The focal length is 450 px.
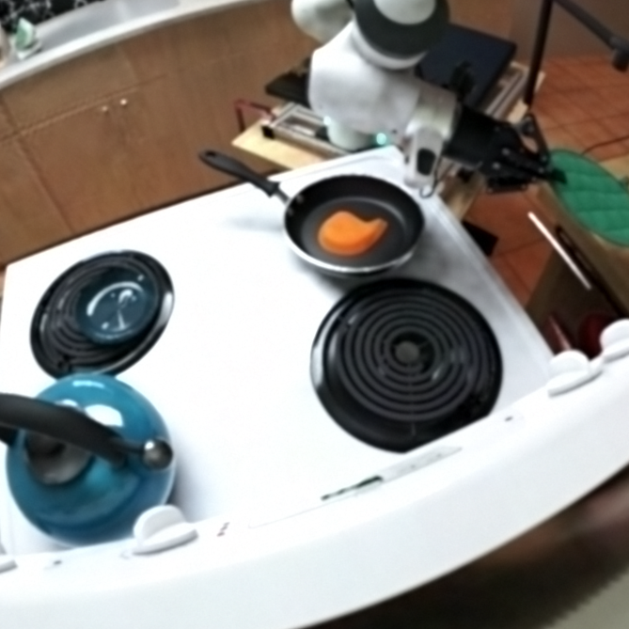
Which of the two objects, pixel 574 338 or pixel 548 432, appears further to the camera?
pixel 574 338

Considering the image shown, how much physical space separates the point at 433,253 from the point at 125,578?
0.570m

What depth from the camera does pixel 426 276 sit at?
0.621 metres

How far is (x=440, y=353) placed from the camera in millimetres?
544

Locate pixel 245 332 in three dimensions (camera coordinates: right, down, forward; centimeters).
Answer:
(-9.0, 2.4, 58.5)

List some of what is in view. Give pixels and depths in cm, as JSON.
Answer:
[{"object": "blue kettle", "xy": [82, 502], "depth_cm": 35.3}, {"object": "green mat", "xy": [593, 196], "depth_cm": 51.3}, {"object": "black pan", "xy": [376, 194], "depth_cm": 69.0}]

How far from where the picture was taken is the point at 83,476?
1.190 ft

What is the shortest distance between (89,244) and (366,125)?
1.641ft

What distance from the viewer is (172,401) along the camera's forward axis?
533 millimetres

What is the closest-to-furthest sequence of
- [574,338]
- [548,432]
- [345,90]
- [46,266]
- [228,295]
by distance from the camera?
1. [548,432]
2. [345,90]
3. [228,295]
4. [46,266]
5. [574,338]

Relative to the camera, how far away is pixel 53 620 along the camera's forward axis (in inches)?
7.47

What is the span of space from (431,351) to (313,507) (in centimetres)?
36.2

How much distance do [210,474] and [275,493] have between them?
0.079 metres

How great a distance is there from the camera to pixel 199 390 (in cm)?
54.1

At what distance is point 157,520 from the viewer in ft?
0.889

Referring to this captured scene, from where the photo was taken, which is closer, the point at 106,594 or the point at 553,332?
the point at 106,594

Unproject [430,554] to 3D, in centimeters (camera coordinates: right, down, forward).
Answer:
(6.4, 12.9, 21.4)

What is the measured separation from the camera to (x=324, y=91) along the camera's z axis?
1.529 feet
